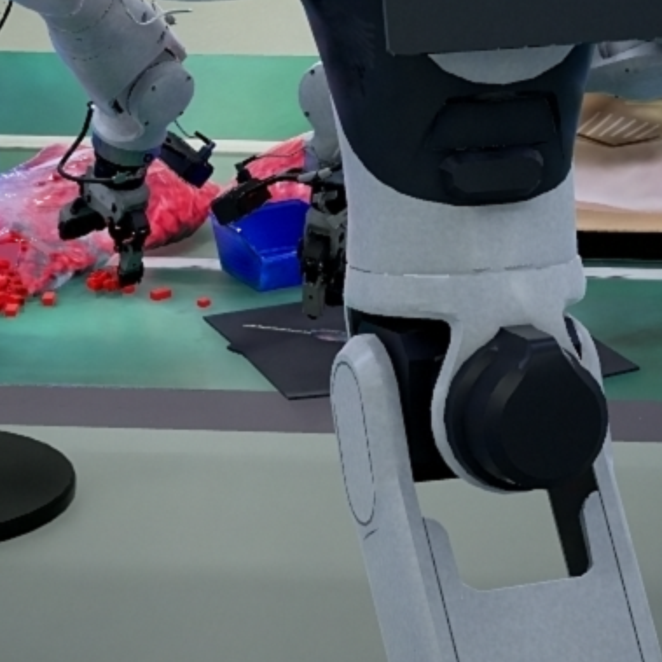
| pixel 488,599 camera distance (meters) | 3.84 |
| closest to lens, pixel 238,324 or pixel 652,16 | pixel 652,16 |
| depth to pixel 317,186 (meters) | 4.20 |
